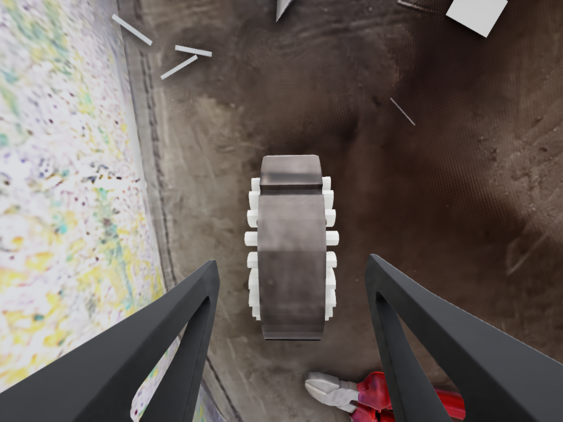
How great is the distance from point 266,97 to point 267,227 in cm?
11.6

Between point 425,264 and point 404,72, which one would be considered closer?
point 404,72

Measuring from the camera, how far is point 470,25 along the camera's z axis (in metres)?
0.17

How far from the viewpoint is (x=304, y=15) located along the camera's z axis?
17.1cm

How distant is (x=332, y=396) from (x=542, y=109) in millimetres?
265

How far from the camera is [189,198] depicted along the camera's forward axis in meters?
0.20

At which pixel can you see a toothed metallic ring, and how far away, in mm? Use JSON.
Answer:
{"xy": [281, 211], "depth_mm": 105}

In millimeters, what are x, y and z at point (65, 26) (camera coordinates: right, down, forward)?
(-121, -103, 148)

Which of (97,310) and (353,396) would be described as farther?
(353,396)

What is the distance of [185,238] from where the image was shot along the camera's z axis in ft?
0.68

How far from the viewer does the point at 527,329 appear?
0.706ft

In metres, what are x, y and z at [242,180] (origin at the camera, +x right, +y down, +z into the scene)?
(-0.029, -0.023, 0.196)

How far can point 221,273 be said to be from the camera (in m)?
0.21

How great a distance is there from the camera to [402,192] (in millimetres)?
194

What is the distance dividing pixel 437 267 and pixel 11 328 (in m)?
0.25

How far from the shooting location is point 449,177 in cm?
19.0

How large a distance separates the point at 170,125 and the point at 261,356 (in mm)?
202

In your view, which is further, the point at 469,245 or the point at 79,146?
the point at 469,245
